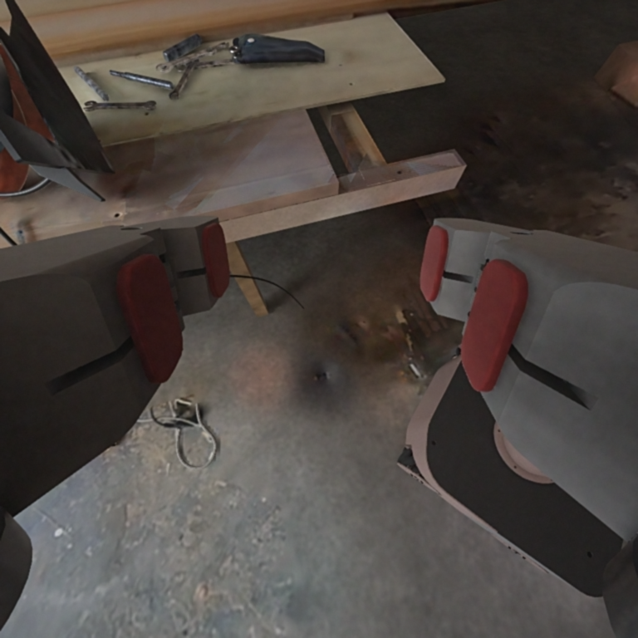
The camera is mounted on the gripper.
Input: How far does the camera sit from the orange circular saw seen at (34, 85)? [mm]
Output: Maybe 302 millimeters.
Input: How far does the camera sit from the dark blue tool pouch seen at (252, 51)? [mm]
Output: Maybe 492 millimeters.
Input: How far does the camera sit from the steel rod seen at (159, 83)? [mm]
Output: Maybe 478 millimeters.
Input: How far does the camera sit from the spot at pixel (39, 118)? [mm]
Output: Maybe 397 millimeters.
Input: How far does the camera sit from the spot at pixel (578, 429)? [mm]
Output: Maybe 44 millimeters.
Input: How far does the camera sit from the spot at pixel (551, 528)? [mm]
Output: Maybe 642 millimeters.
